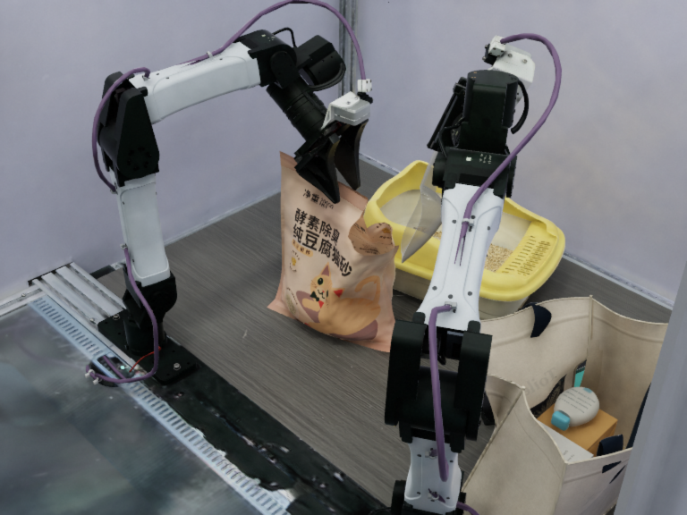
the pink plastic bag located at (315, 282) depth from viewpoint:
1.46m
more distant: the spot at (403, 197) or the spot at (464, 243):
the spot at (403, 197)
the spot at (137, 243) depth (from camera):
1.32m
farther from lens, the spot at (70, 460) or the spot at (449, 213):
the spot at (70, 460)
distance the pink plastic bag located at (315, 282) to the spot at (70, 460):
0.48m
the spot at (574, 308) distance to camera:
1.18m
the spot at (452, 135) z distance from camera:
1.06m
